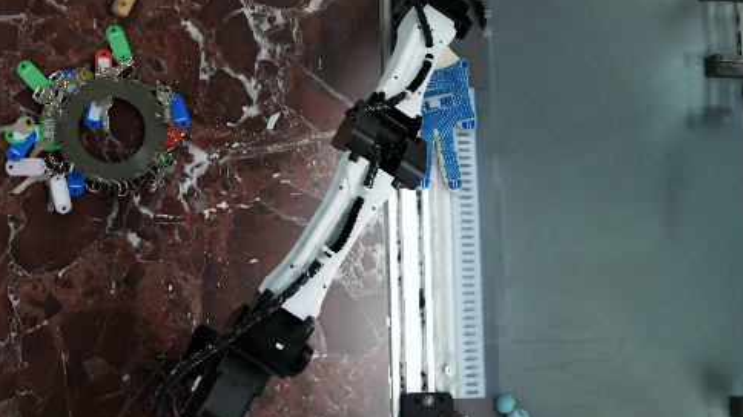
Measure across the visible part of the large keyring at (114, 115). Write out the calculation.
Actual span ≈ 22.6 cm
Edges: (7, 156), (174, 93)
Span in pixels = √((174 − 7)² + (156 − 93)²) = 178 px
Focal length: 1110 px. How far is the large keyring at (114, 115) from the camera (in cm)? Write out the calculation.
Depth = focal length × actual span ÷ span in pixels = 1110 × 22.6 ÷ 178 = 140.9 cm
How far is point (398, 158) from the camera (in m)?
1.175
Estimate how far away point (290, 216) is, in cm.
147.1
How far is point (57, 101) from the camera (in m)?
1.417
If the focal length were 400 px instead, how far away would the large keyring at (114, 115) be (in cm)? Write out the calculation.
Depth = focal length × actual span ÷ span in pixels = 400 × 22.6 ÷ 178 = 50.8 cm
